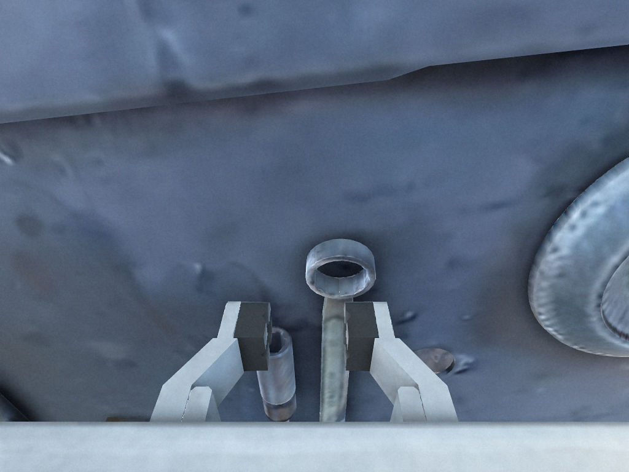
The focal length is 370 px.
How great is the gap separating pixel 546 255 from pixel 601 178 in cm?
2.9

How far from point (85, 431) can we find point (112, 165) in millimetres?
74

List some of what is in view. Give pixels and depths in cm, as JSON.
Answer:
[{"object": "grey wrench", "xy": [324, 284], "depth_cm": 13.3}]

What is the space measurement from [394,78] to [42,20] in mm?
85

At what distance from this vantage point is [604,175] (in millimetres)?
110

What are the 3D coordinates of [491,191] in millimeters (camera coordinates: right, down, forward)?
(57, -14, 117)

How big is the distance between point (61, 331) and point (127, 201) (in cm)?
8.3

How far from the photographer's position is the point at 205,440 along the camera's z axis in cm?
8.0

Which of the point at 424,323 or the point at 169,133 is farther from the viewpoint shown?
the point at 424,323

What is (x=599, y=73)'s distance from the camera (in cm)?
9.6

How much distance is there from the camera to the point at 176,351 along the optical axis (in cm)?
16.8

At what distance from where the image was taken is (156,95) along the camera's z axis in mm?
94

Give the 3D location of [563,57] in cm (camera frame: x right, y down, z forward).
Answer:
(6.4, -4.6, 9.4)

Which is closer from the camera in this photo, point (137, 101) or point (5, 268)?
point (137, 101)

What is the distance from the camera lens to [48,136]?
109 mm

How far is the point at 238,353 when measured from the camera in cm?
11.6

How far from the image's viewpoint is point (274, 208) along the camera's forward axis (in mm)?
122

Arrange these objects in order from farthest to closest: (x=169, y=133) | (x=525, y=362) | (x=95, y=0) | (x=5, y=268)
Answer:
1. (x=525, y=362)
2. (x=5, y=268)
3. (x=169, y=133)
4. (x=95, y=0)
